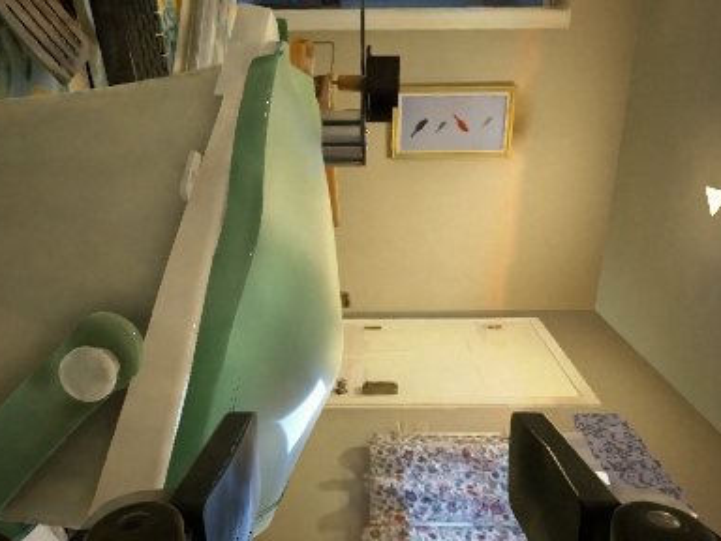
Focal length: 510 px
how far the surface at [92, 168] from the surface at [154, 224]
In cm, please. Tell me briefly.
roughly 3.1 cm
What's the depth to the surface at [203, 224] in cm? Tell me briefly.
It's 14.6 cm away.
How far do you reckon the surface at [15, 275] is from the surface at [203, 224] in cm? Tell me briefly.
6.2 cm
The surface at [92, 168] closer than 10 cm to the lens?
no
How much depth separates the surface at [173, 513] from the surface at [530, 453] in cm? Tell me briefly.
2.9 cm farther.
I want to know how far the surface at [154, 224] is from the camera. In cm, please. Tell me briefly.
The depth is 15.5 cm.
